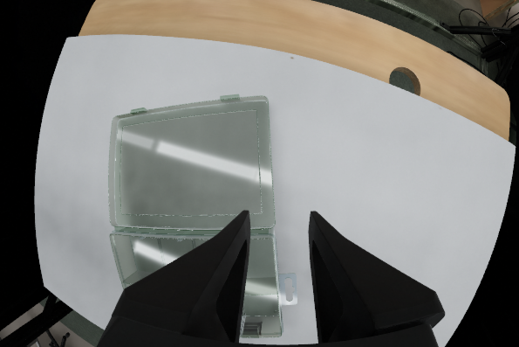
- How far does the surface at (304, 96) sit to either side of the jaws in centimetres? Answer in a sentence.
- That's 2.7 centimeters right.
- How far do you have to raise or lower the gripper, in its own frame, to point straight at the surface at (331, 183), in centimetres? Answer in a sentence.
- Go 5.4 centimeters down.
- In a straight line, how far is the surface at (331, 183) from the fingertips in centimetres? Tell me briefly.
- About 14.5 centimeters from the surface at (331, 183).
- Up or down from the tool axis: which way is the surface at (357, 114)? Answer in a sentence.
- Shift up.
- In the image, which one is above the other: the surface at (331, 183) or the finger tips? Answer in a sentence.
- In the image, the surface at (331, 183) is above the finger tips.
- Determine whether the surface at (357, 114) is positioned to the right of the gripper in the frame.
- yes
